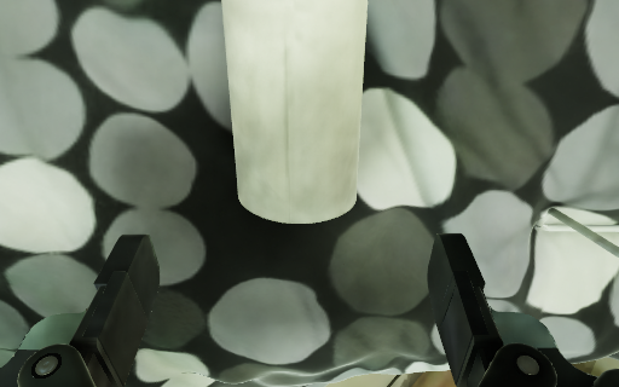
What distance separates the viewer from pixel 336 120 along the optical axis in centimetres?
18.8

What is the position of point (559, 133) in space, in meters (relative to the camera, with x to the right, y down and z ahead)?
(0.155, -0.037, 0.277)

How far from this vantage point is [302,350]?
32.2 cm

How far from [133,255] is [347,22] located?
117mm

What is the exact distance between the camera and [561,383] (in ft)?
0.305

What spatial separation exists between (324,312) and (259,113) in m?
0.169

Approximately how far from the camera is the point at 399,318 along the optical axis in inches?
12.62

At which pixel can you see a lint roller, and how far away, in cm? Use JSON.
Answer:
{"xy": [301, 47], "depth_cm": 16.9}

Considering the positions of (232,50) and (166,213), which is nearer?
(232,50)

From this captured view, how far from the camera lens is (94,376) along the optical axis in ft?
0.329

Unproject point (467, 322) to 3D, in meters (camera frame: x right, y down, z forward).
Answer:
(0.036, 0.030, 0.103)

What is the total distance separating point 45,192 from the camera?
231 mm

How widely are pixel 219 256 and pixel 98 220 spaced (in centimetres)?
7.0

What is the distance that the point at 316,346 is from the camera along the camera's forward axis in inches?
12.68

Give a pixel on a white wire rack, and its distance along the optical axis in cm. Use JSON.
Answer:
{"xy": [555, 213], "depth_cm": 32.8}

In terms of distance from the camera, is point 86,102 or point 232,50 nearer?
point 232,50

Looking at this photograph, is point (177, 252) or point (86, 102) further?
point (177, 252)

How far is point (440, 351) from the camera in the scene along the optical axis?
1.164 feet

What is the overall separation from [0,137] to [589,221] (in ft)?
1.299
